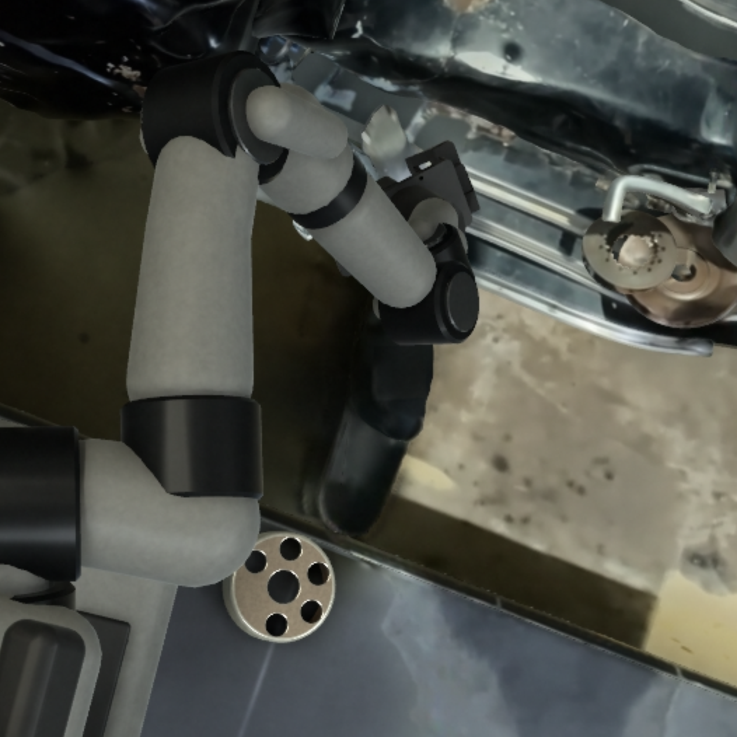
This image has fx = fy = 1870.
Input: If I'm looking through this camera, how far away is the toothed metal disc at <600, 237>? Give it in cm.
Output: 180 cm.
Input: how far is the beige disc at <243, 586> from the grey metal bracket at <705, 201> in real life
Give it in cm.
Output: 56 cm.
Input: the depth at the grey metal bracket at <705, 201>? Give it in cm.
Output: 174 cm.
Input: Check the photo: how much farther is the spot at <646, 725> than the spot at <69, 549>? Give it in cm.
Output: 78 cm.
